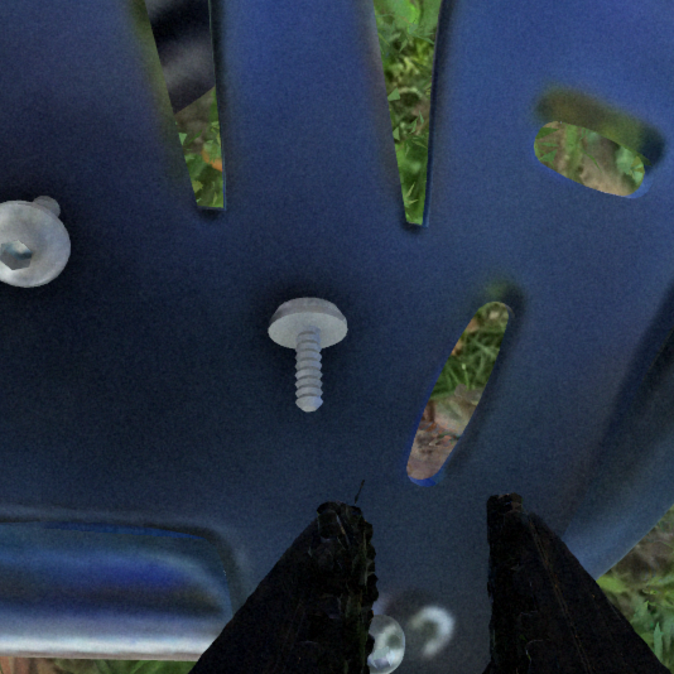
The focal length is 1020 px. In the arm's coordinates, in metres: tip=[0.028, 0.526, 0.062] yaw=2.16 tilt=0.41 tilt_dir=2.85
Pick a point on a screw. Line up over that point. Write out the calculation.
Screw: at (38, 239)
Where the gripper would land: (321, 403)
Gap right in the image ~ -0.034 m
Gap up in the image ~ 0.025 m
Image right, in the arm's axes = (cos(yaw), sin(yaw)) = (cos(2.16), sin(2.16)) = (-0.556, 0.831)
Image up, in the arm's axes = (-sin(yaw), cos(yaw)) = (-0.831, -0.556)
Move = gap right * image right + gap up * image up = -0.034 * (-0.556, 0.831) + 0.025 * (-0.831, -0.556) = (-0.002, -0.042) m
Target = tip + move = (0.028, 0.526) + (-0.002, -0.042) = (0.026, 0.484) m
Length of the move = sqrt((-0.002)**2 + (-0.042)**2) = 0.042 m
Lined up already (within 0.02 m)? 0.042 >= 0.02, so no
